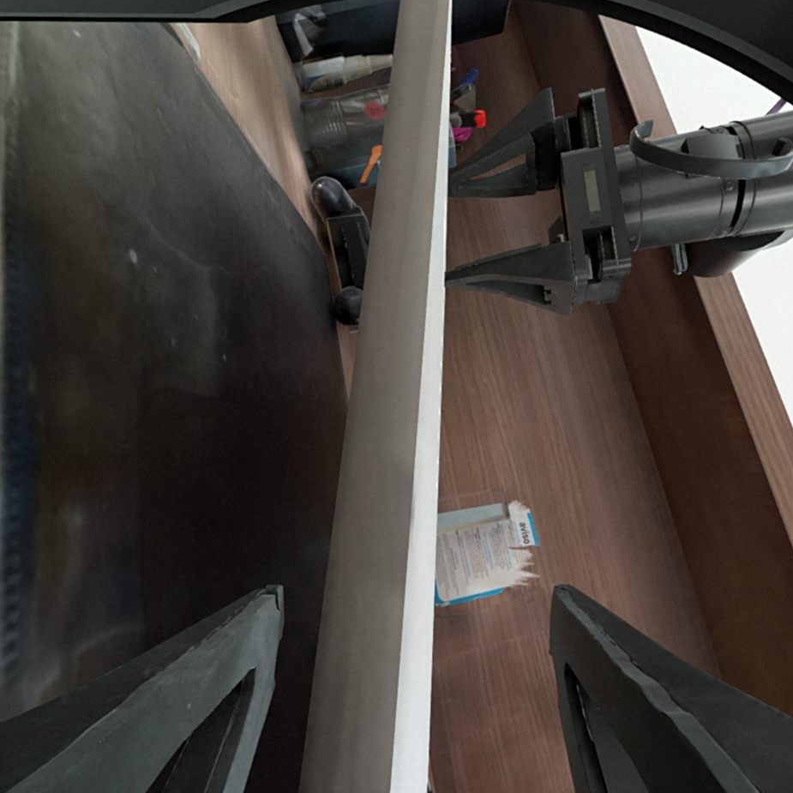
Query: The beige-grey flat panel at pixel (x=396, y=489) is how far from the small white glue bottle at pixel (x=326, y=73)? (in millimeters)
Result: 526
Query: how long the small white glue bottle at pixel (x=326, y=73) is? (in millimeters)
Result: 96
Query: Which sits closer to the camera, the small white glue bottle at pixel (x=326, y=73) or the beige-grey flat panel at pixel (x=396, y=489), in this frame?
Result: beige-grey flat panel
